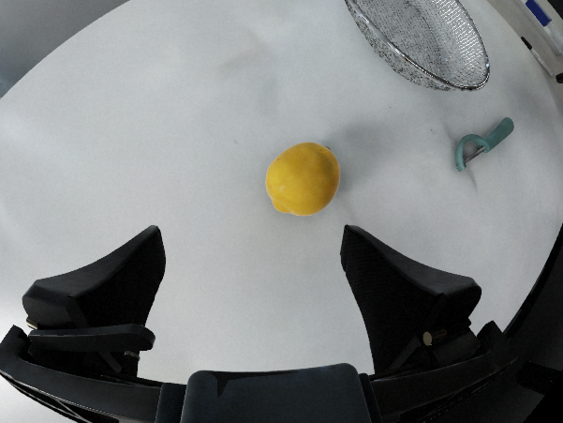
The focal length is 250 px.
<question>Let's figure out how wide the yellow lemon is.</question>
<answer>59 mm</answer>
